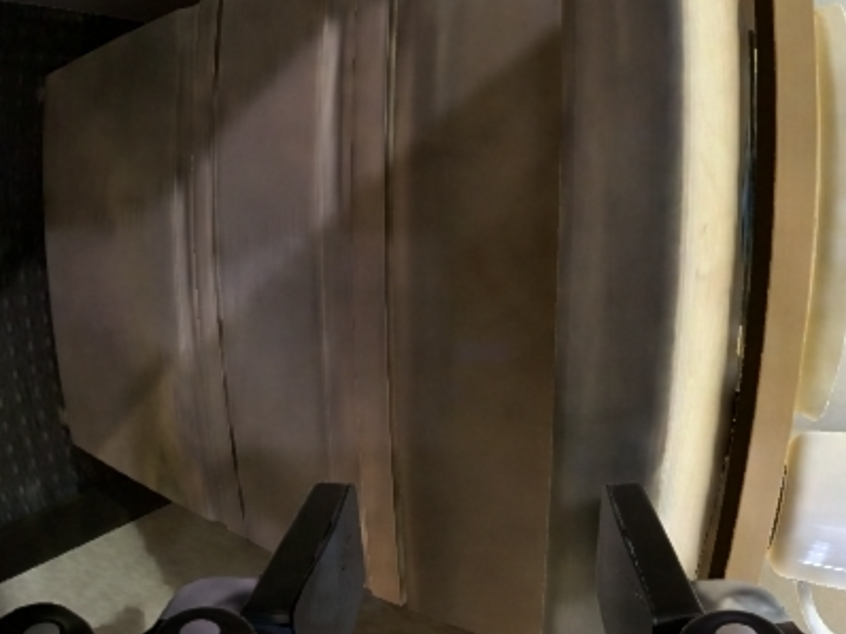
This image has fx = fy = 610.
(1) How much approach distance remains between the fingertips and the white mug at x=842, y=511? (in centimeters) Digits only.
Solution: 13.4
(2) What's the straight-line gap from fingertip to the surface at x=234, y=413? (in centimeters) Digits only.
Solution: 33.0
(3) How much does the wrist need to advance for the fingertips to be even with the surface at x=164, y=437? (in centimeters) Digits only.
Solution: 31.1
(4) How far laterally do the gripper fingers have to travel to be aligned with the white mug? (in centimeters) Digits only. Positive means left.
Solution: -16.8
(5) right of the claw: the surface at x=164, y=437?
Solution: no
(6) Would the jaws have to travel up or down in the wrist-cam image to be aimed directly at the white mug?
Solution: down
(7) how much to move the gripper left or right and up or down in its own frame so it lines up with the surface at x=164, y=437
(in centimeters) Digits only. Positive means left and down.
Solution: 26.5, 11.9
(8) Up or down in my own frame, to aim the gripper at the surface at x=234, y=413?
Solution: down
